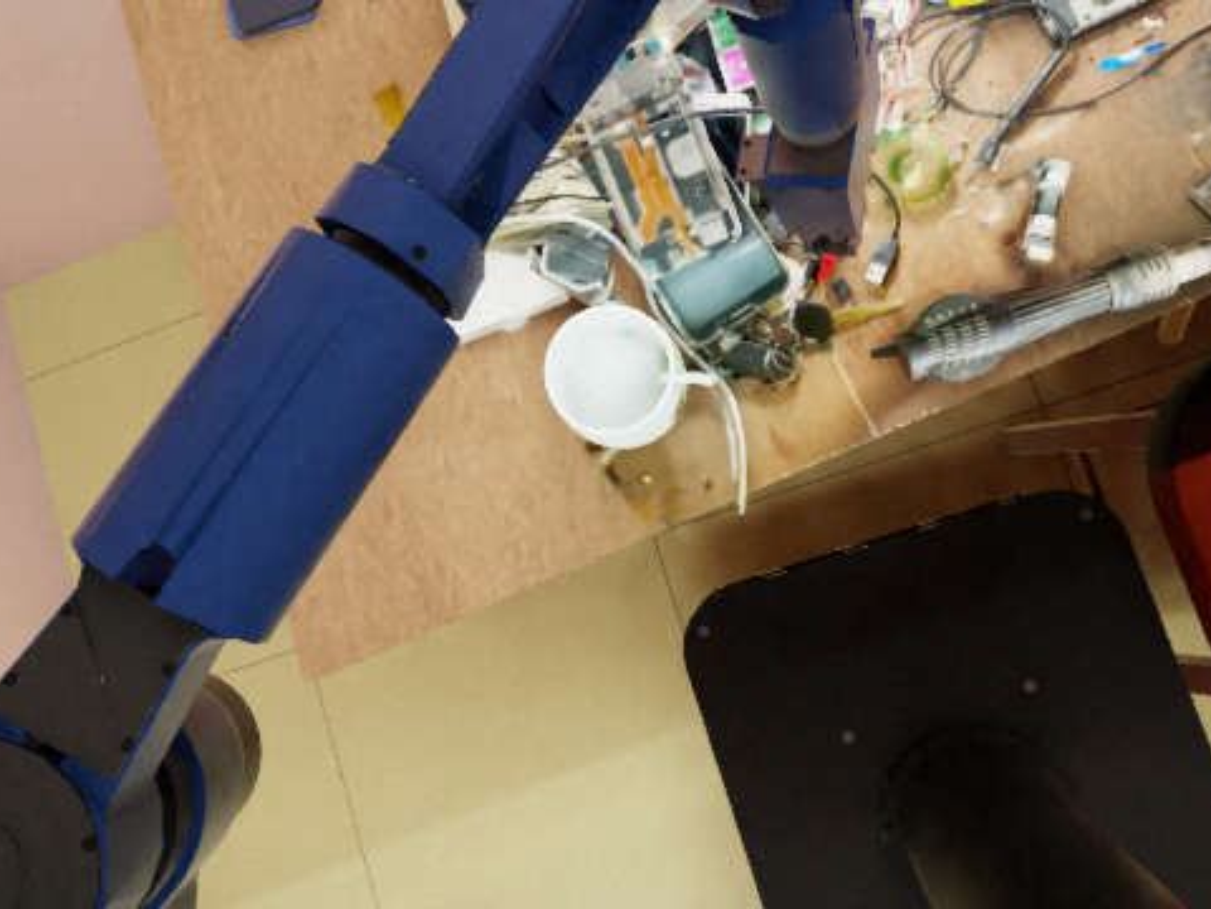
Question: Grasp planning: width of the mug? In millimetres, please.
Answer: 103 mm

Question: Range to the grey charger? In millimetres, please.
Answer: 652 mm

Question: From the hot air gun at (980, 321), how far is the mug at (601, 392)? In millimetres, please.
Answer: 264 mm

